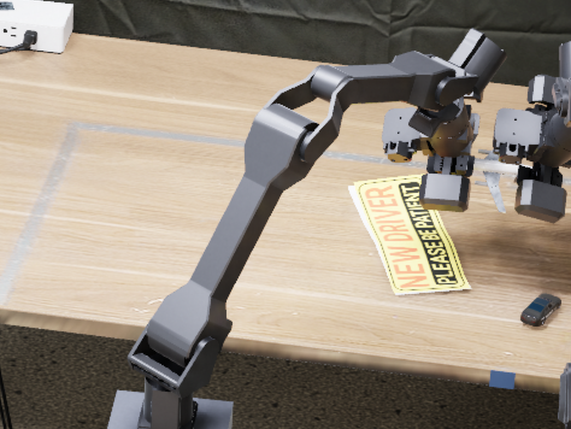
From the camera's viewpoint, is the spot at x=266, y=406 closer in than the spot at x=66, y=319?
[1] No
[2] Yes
[1]
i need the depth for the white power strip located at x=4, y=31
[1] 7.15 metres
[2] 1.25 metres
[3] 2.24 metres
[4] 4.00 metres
[4]
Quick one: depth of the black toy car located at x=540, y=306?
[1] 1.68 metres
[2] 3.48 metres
[2]
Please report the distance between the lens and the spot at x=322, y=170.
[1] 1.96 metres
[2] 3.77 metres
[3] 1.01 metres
[2]
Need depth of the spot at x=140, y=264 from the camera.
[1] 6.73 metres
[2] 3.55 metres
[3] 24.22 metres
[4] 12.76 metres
[2]
